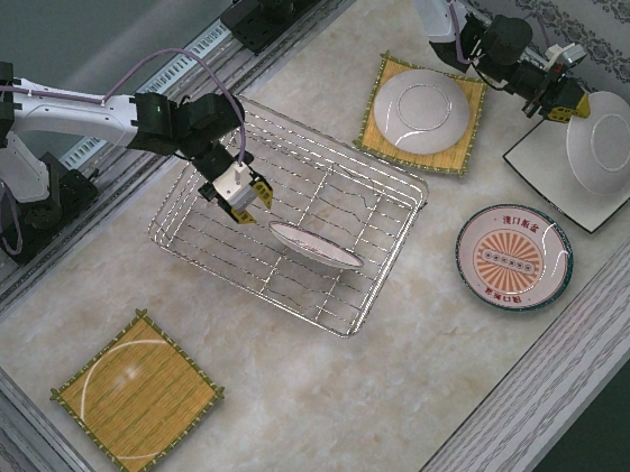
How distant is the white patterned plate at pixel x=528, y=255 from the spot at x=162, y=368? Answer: around 0.67 metres
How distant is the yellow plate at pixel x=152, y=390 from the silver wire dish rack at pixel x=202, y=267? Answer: around 0.23 metres
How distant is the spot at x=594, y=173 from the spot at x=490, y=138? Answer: around 0.22 metres
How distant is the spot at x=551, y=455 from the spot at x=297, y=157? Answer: around 1.11 metres
